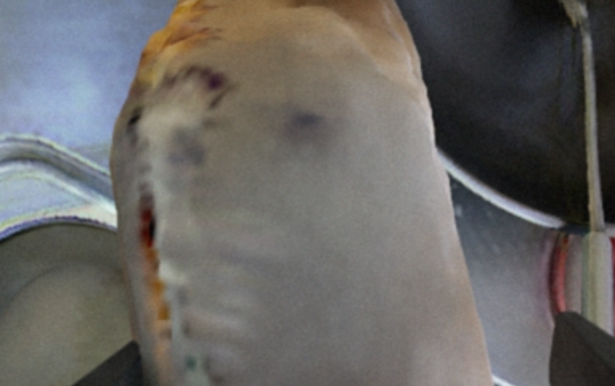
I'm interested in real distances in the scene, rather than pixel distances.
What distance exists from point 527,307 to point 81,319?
29.4 centimetres

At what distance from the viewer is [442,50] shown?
0.422 metres

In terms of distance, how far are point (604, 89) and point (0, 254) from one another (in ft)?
1.199

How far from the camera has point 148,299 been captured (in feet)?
0.326

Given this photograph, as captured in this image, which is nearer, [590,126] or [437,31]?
[590,126]

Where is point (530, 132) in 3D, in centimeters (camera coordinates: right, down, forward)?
(13.3, -3.6, 42.2)

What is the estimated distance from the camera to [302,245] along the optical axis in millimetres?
89

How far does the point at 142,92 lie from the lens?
0.115 metres

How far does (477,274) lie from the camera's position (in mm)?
419

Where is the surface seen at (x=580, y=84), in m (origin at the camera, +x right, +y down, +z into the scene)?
(0.174, -0.069, 0.449)

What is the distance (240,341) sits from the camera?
0.090 m

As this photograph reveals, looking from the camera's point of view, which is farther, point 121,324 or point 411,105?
point 121,324

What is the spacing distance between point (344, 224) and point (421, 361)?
1.9 centimetres

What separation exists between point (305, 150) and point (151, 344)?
0.033m

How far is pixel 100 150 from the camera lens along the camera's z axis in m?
0.375

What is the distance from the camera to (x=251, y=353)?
90 millimetres

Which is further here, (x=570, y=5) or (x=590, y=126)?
(x=570, y=5)

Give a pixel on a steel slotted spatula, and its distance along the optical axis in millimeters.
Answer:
(599, 253), 313 millimeters
